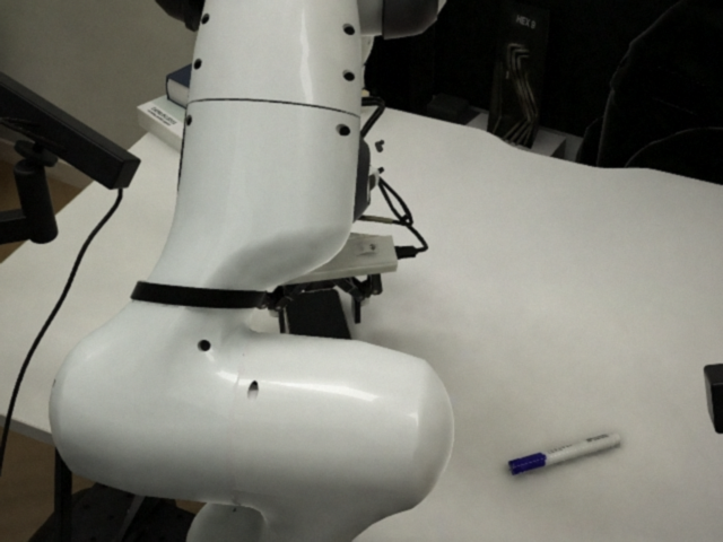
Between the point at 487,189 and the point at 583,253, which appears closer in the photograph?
the point at 583,253

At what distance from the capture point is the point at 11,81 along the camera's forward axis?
42.01 inches

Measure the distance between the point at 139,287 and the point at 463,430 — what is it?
66.6 cm

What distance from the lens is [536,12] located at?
1.993 m

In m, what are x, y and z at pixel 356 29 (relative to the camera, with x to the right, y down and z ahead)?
(-0.003, -0.150, 0.734)

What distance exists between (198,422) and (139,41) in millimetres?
2019

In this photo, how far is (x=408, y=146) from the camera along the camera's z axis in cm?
178.1

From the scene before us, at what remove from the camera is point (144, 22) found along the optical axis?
2550mm

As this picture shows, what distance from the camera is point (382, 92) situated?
2.132m

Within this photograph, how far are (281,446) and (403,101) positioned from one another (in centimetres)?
149.0

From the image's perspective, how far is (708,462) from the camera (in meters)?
1.283

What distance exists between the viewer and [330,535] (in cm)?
73.4

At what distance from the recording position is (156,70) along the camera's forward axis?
2613mm

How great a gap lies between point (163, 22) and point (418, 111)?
0.672m

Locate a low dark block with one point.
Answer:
[458, 106]

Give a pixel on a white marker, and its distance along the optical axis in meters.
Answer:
[564,452], 1.276 meters

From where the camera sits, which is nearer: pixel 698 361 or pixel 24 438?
pixel 698 361

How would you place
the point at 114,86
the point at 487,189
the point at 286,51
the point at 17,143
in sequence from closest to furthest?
the point at 286,51 → the point at 17,143 → the point at 487,189 → the point at 114,86

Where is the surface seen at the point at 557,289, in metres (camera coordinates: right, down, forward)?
(0.251, 0.024, 1.514)
